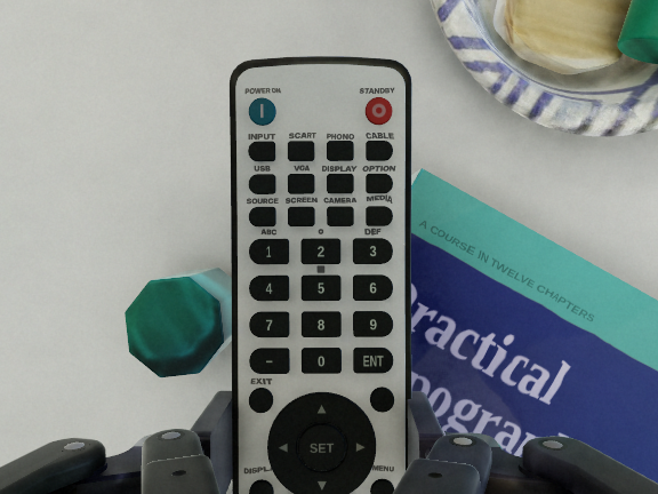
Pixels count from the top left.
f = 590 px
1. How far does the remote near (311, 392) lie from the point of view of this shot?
about 6.4 inches
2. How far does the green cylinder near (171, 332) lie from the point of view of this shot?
about 9.0 inches
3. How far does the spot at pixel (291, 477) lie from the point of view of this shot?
about 6.3 inches
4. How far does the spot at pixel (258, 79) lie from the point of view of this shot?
about 6.3 inches
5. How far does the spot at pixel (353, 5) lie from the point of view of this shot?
about 10.9 inches
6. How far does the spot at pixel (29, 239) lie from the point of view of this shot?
about 11.2 inches
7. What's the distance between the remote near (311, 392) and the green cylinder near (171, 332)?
about 3.5 inches
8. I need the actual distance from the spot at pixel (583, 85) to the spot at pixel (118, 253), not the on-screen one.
about 9.2 inches
